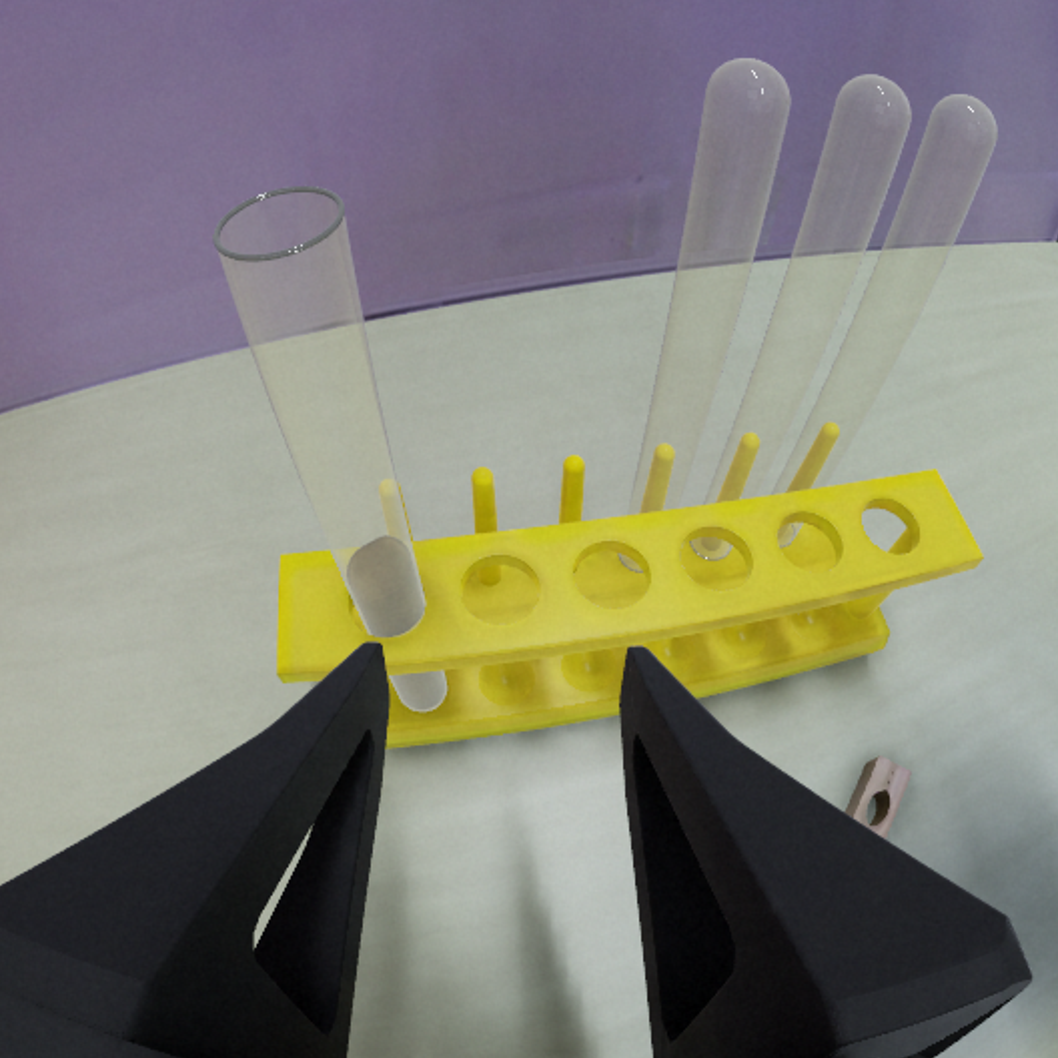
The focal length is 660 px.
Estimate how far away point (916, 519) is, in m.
0.20
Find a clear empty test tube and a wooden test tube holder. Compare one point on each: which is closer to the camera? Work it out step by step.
Clear empty test tube: at (720, 277), depth ≈ 15.4 cm
Wooden test tube holder: at (878, 772), depth ≈ 21.5 cm
Depths: 15.4 < 21.5
Closer to the camera: clear empty test tube
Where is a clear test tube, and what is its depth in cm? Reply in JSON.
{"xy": [359, 499], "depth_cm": 12.4}
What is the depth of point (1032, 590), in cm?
27.4
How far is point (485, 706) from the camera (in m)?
0.24
